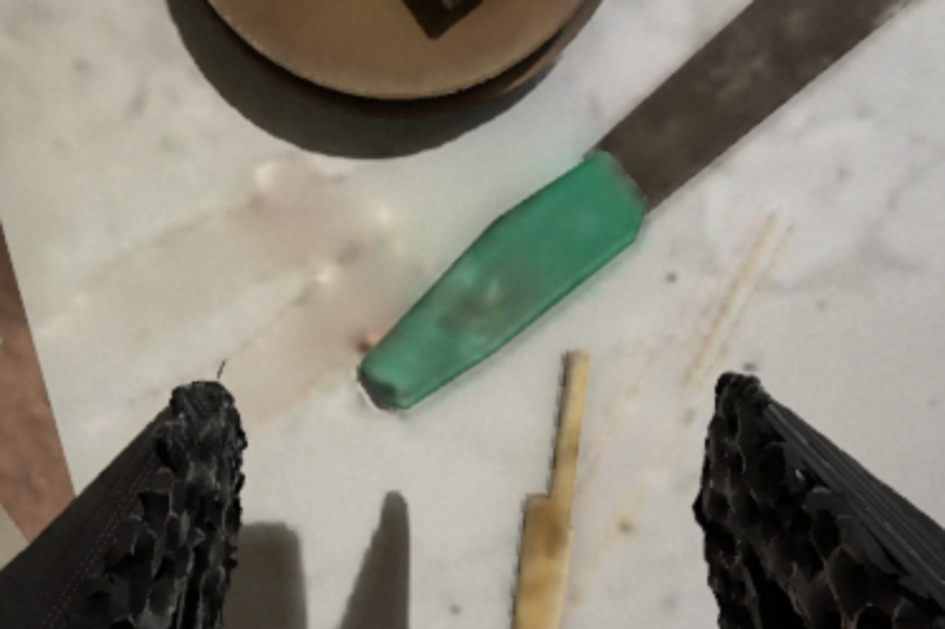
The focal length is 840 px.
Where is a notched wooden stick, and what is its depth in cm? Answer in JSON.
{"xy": [544, 599], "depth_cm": 25.9}
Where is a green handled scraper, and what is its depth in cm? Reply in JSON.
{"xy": [488, 281], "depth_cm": 22.8}
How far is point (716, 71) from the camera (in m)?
0.221
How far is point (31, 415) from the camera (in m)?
0.424
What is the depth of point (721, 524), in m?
0.094
